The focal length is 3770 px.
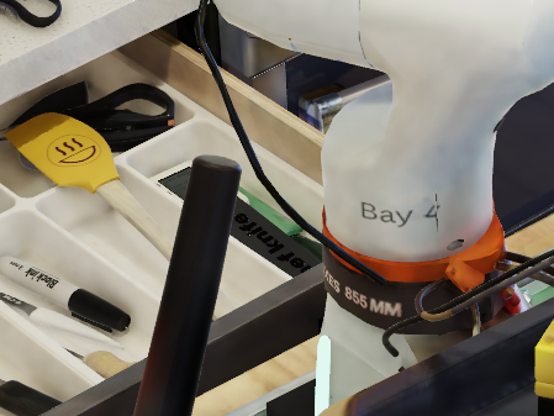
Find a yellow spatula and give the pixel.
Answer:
(70,147)

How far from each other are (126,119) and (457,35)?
0.847 meters

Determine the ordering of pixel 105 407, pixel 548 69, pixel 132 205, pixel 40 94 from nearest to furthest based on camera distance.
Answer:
pixel 548 69
pixel 105 407
pixel 132 205
pixel 40 94

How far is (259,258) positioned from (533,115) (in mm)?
529

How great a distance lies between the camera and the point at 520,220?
3455mm

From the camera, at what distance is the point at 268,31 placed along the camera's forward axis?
2.389 m

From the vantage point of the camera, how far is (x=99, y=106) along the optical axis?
3.142 m

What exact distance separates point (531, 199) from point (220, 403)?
85.3 cm

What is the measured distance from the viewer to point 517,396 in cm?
236.6

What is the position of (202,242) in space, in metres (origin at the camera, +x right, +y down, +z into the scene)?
(-0.040, 0.019, 2.028)

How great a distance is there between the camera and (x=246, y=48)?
3.113 m

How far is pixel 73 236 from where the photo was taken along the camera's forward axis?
117.44 inches

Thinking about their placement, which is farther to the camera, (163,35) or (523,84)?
(163,35)

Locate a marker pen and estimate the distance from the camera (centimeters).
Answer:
[28, 273], 299.3 centimeters

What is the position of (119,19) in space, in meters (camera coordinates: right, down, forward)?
(-0.128, -0.153, 3.056)

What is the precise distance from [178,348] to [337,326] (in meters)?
0.463

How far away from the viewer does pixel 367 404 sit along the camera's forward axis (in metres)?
2.313

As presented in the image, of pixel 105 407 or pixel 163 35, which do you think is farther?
pixel 163 35

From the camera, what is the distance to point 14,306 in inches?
117.45
